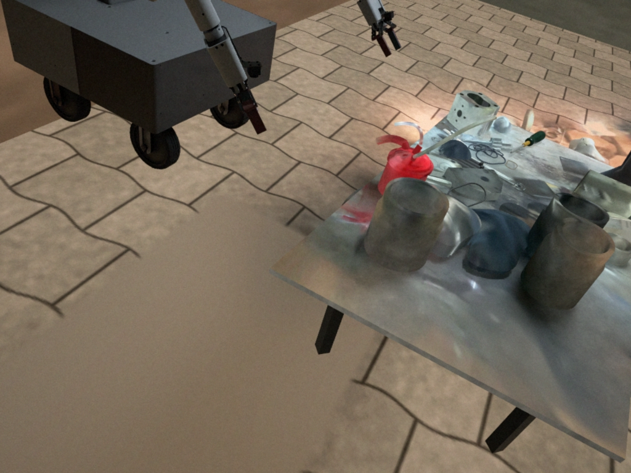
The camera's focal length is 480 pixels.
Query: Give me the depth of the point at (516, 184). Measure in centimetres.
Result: 119.6
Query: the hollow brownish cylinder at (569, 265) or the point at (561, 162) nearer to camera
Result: hollow brownish cylinder at (569, 265)
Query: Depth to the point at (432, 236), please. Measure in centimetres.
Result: 83.5
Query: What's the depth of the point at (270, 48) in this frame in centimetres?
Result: 159.1
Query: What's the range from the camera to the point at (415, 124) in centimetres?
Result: 101.0
